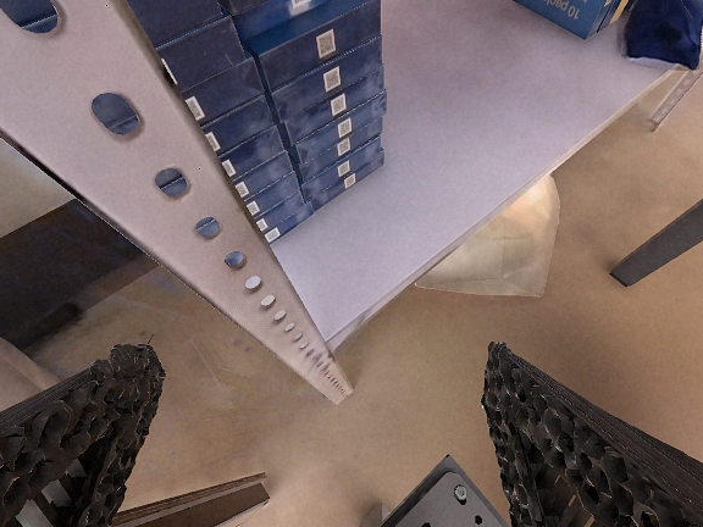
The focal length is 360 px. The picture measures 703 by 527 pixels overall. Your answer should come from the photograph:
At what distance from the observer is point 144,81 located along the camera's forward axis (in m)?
0.088

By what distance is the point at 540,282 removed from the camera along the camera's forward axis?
23.73 inches

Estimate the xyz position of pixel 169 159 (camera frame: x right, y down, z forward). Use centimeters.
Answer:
(-5.1, -2.9, 10.6)

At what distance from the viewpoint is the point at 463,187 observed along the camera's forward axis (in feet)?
1.310

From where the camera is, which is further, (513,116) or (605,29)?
(605,29)

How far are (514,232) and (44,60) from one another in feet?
1.836

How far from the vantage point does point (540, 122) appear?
435mm

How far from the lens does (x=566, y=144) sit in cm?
41.7

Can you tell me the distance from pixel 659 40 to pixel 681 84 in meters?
0.442

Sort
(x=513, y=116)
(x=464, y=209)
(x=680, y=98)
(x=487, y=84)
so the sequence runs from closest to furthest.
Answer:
(x=464, y=209) < (x=513, y=116) < (x=487, y=84) < (x=680, y=98)

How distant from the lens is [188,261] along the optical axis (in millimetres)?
141

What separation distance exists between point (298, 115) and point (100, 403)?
0.249 meters

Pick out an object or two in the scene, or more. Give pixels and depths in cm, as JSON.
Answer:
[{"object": "stacked carton", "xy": [214, 99], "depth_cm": 23.2}]

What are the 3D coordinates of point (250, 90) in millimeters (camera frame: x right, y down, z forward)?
(-65, -113, 243)

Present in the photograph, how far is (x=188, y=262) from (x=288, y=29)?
181 millimetres

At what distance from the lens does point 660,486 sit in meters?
0.046

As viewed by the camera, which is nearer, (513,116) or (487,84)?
(513,116)

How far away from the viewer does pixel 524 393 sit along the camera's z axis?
0.081 m
